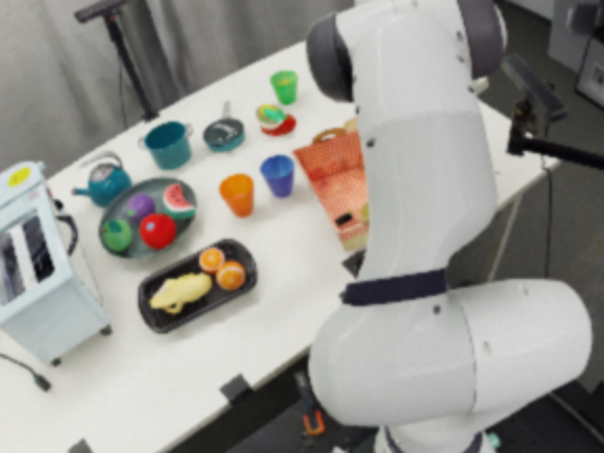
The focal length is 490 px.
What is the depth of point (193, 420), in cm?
84.5
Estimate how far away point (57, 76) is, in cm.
145.9
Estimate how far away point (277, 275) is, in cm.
99.3
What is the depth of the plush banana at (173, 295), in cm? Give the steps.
True span ≈ 11.6 cm
Endpoints: (156, 308), (203, 274)
Span in pixels = √((203 − 156)² + (308 − 274)²) = 58 px
Depth = focal length × true span ÷ span in pixels = 490 × 11.6 ÷ 58 = 98.0 cm
